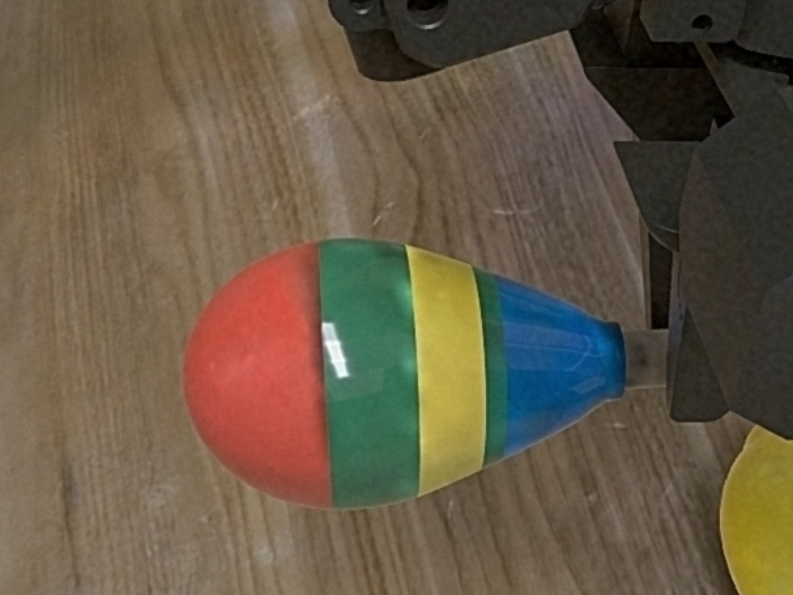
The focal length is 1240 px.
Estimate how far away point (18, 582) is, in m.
0.490
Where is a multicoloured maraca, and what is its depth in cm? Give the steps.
Pixel: (422, 403)
Endpoints: (182, 374), (665, 374)
Apparent size = 665 - 182 = 483 px
Actual size ~ 10.0 cm
Distance from the camera = focal length * actual size / apparent size = 1240 * 10.0 / 483 = 25.7 cm
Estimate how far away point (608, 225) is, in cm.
49.5
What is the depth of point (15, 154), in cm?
62.5
